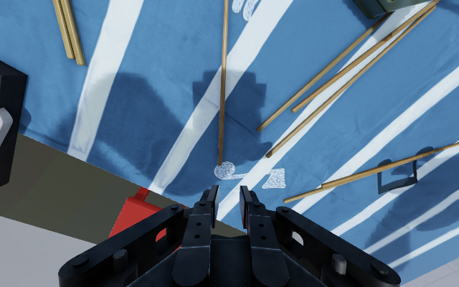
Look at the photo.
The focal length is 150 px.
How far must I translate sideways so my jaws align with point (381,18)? Right by 18.3 cm
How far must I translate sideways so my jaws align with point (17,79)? Left by 25.7 cm
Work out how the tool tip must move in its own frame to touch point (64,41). Left by 19.0 cm, then up by 16.6 cm, then forward by 4.4 cm
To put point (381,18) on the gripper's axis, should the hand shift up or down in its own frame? Up
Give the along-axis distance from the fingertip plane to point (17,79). 5.0 cm
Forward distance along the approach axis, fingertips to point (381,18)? 5.5 cm
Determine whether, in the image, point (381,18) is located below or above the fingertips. Above
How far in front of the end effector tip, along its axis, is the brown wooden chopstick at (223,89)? 7.1 cm
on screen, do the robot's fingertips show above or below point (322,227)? Above
